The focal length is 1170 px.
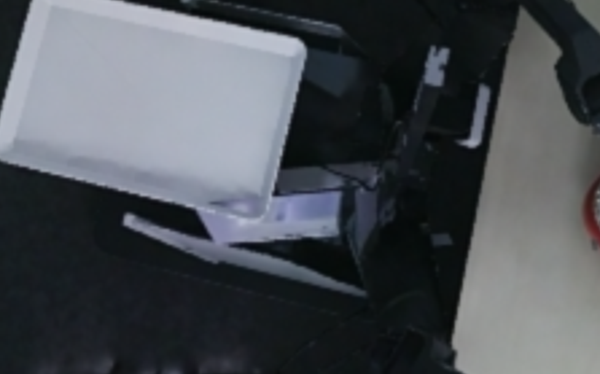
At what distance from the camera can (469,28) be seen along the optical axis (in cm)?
186.8

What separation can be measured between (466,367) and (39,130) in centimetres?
77.0

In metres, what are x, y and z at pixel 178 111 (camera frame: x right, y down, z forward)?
(-0.196, -0.122, 1.887)

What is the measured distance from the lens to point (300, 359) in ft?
8.447

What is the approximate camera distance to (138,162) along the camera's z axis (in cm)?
187.9

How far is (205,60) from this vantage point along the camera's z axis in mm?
1897

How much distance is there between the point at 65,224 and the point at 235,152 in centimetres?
89.4

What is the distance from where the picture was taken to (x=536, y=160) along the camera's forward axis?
6.109 feet

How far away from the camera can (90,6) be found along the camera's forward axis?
1900mm

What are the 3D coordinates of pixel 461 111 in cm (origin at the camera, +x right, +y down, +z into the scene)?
(18.6, -8.8, 139.4)

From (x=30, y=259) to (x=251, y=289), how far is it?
0.533 meters

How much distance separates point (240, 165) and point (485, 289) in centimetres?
42.0

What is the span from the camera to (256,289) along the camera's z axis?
2.487 m

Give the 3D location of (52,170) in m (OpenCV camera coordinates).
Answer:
(-0.395, -0.025, 1.846)

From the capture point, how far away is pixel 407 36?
2.675 meters

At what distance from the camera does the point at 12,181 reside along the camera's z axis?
8.751ft
